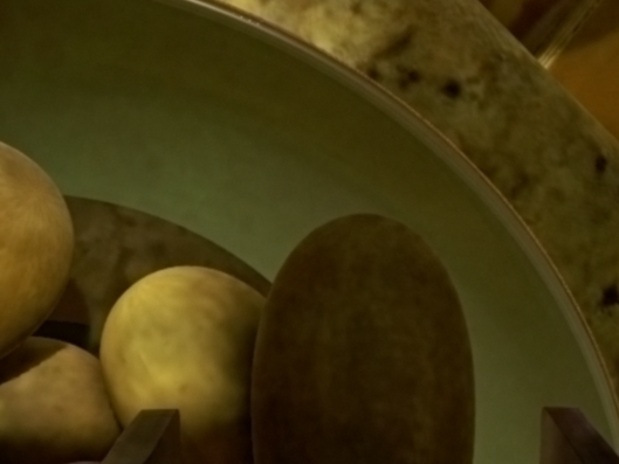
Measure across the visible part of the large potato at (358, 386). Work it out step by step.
True span ~ 4.8 cm
Edge pixels: (251, 386), (474, 386)
Span in the image = 474 - 251 = 223 px
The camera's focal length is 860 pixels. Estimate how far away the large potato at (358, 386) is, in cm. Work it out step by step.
Distance from the camera = focal length * true span / span in the image = 860 * 4.8 / 223 = 18.5 cm
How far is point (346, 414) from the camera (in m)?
0.172
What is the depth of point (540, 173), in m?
0.295
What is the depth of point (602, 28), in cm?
101.0
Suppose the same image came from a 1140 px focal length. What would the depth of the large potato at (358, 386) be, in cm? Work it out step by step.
Distance from the camera = focal length * true span / span in the image = 1140 * 4.8 / 223 = 24.5 cm
